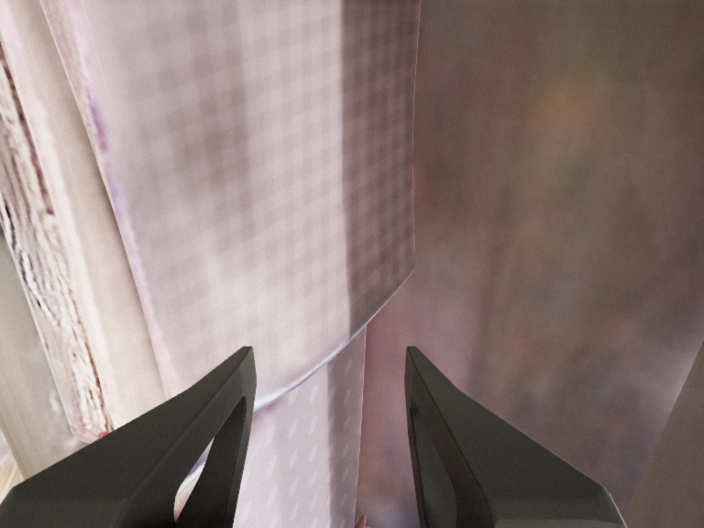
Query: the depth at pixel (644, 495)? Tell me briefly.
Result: About 48.9 cm from the camera.
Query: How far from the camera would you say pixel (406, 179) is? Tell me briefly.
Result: It's about 41.0 cm away.
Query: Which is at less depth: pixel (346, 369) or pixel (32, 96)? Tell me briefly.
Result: Pixel (32, 96) is in front.
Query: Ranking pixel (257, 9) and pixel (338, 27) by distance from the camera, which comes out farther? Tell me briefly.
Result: Pixel (338, 27) is further away.
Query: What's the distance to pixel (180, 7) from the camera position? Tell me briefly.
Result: I'd say 18.6 cm.
